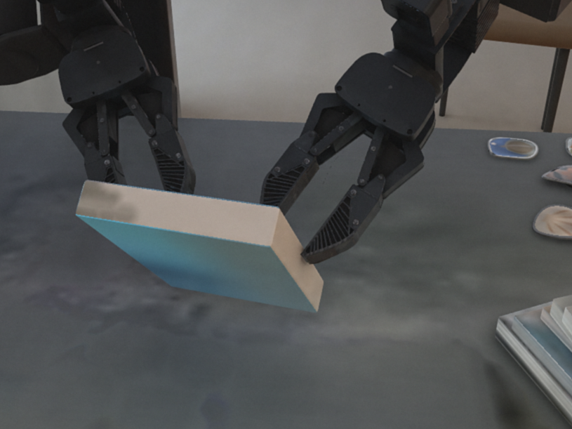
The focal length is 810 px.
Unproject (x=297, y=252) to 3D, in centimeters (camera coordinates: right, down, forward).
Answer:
(0.9, 2.9, 61.6)

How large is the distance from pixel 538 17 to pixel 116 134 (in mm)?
376

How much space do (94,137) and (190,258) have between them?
0.153m

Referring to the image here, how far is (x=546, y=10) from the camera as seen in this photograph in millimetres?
680

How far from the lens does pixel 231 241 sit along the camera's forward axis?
544mm

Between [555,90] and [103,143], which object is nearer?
[103,143]

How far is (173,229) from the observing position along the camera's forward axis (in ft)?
1.812

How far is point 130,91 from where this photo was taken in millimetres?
721

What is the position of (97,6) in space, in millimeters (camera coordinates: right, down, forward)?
(-158, -174, 681)

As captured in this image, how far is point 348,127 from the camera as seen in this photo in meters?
0.648

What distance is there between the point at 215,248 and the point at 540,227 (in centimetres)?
44.9

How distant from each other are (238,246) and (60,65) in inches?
10.35

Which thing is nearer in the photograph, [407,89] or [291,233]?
[291,233]

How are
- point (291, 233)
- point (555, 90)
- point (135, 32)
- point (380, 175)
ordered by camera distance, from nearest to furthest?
point (291, 233)
point (380, 175)
point (135, 32)
point (555, 90)

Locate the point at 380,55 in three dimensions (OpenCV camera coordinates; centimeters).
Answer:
(7.5, -12.6, 64.8)

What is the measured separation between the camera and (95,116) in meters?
0.703

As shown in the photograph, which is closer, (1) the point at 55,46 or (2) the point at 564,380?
(2) the point at 564,380

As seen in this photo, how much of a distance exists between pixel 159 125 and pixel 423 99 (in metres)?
0.218

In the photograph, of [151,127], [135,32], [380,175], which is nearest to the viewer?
[380,175]

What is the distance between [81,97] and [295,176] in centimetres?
19.5

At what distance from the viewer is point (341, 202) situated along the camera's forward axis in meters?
0.634

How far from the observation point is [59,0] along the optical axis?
66.0cm

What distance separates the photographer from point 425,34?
1.907 feet
